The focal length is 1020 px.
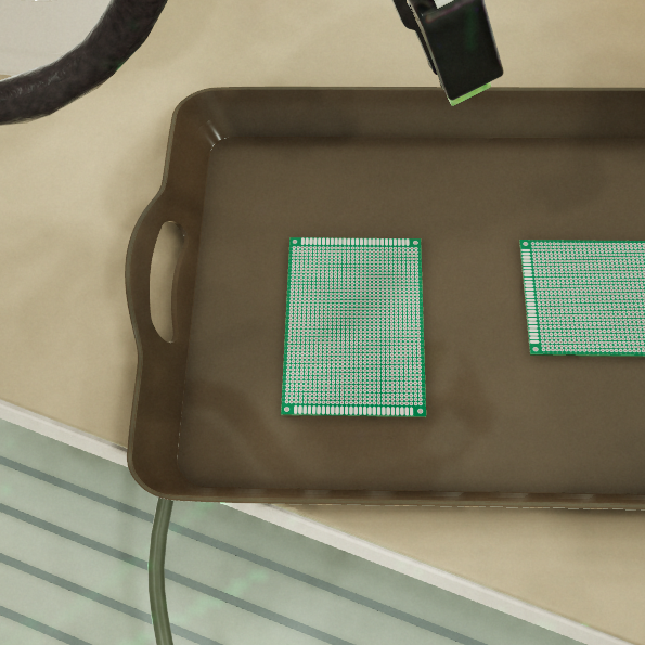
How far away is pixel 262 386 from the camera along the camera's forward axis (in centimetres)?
57.4

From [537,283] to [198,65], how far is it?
284mm

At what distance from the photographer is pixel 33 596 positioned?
2.158 ft

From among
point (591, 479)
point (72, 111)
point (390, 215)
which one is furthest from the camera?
point (72, 111)

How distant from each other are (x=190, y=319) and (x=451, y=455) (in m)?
0.17

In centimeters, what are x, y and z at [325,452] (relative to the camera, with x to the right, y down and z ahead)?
(0.2, 7.0, 55.2)

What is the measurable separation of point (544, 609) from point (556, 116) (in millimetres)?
316

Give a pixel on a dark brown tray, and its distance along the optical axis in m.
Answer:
(581, 186), 0.643 m

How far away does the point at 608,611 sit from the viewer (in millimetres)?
508

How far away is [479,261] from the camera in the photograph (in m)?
0.61

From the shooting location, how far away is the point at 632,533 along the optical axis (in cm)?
52.9

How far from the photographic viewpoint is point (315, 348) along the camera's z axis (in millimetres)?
583

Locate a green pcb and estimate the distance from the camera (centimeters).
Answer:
(334, 333), 58.8 centimeters

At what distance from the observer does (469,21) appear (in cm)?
42.1

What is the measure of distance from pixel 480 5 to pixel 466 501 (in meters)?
0.24

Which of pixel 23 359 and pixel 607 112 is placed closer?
pixel 23 359

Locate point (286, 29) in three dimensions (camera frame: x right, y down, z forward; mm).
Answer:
(-25, -208, 725)

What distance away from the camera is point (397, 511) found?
1.763ft

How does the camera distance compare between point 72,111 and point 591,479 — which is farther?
point 72,111
